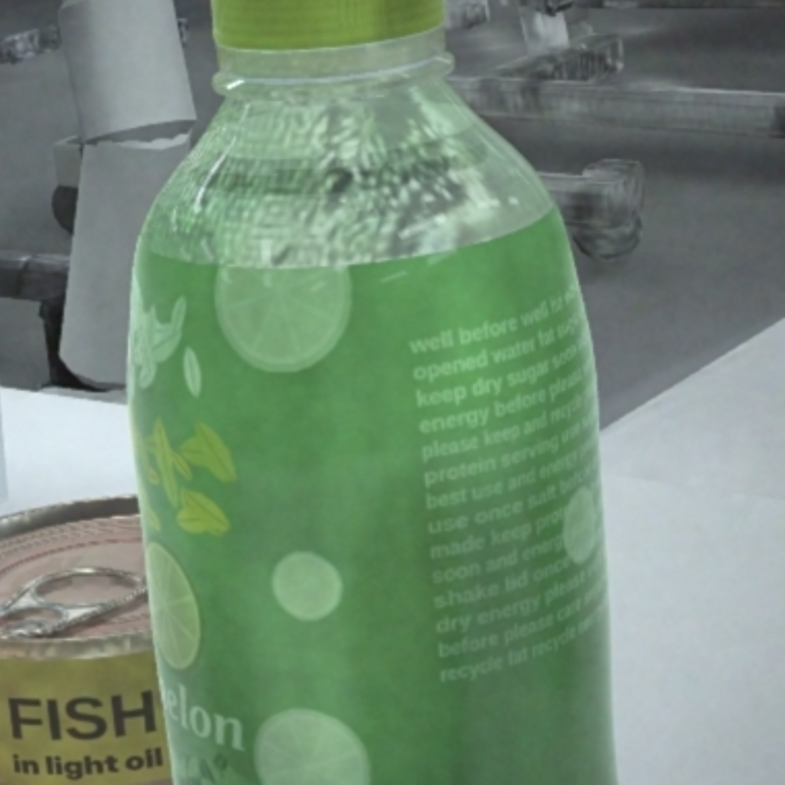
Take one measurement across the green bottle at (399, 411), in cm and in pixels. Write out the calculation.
Physical size ≈ 6.1 cm
Endpoints: (130, 429), (596, 399)
Size in pixels = √((596 - 130)² + (429 - 399)²) = 467 px
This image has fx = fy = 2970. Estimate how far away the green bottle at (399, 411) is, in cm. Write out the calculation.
Depth = focal length × physical size / size in pixels = 2970 × 6.1 / 467 = 38.8 cm
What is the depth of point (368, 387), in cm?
36.9
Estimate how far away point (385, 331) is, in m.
0.368
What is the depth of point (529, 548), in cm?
38.1
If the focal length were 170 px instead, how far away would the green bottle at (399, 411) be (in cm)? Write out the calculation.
Depth = focal length × physical size / size in pixels = 170 × 6.1 / 467 = 2.2 cm
